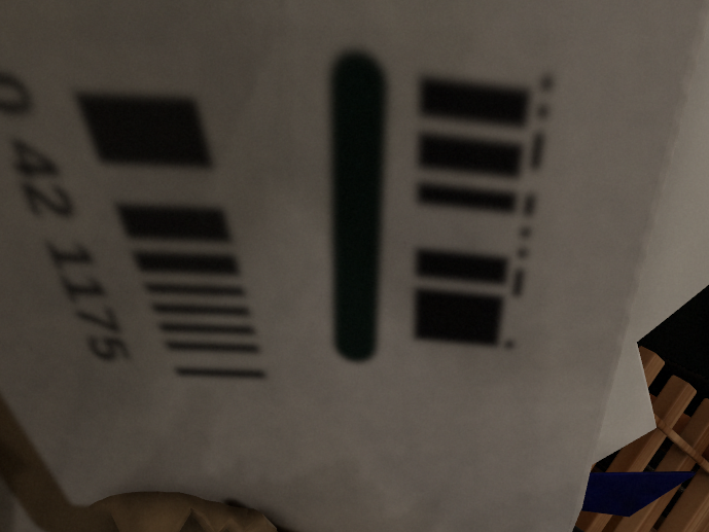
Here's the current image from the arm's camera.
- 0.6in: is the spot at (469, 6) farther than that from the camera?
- yes
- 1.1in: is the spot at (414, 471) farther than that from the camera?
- yes
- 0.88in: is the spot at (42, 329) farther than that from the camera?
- yes
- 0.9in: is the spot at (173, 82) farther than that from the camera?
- yes
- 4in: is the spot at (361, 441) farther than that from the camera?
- no
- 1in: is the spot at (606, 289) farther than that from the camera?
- yes
